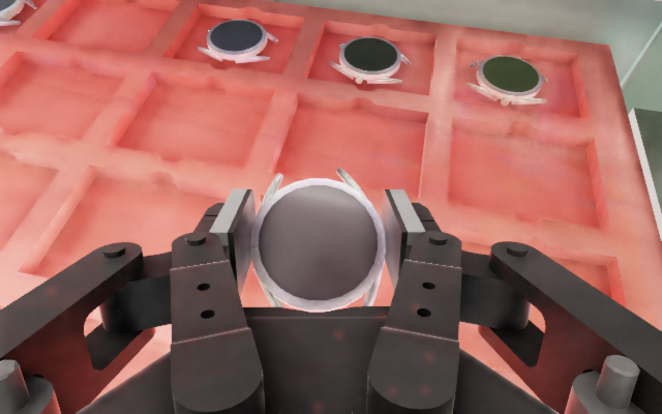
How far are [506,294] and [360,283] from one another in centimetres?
5.0

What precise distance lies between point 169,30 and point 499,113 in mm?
255

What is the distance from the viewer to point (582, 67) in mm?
329

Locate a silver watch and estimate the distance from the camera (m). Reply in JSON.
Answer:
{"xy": [514, 72], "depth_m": 0.324}

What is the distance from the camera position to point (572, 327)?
8.6 cm

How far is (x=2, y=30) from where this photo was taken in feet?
1.181

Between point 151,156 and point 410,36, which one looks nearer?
point 151,156

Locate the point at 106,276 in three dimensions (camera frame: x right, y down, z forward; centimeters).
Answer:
(-4.9, 1.5, 9.7)

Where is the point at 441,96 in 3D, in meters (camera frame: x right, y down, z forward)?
(0.076, -0.076, 0.308)

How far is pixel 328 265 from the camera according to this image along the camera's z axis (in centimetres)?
14.7

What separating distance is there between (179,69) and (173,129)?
51mm

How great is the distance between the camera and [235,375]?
6.0 cm

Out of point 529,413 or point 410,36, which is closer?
point 529,413

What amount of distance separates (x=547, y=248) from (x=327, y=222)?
0.152 m

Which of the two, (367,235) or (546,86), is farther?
(546,86)

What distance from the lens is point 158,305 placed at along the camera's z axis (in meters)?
0.110

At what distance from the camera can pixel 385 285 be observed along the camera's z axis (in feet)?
0.779

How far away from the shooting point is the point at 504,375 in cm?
20.2
